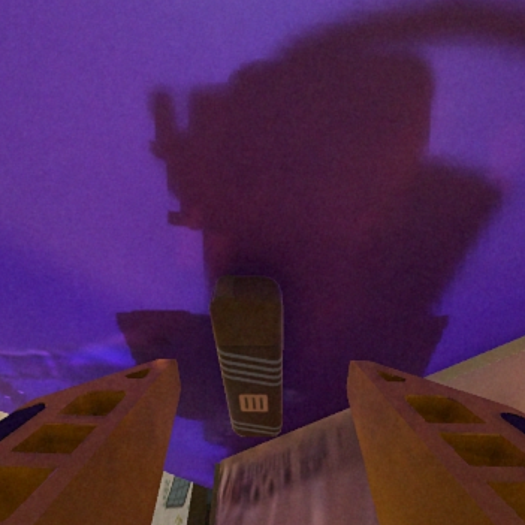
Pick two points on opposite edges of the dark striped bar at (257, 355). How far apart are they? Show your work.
Real size ≈ 2.0 cm
Opposite edges: (218, 355), (282, 355)
Size in pixels = 282 − 218 = 64 px
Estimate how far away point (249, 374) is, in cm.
9.6
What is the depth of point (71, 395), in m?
0.068
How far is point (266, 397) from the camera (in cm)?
10.3
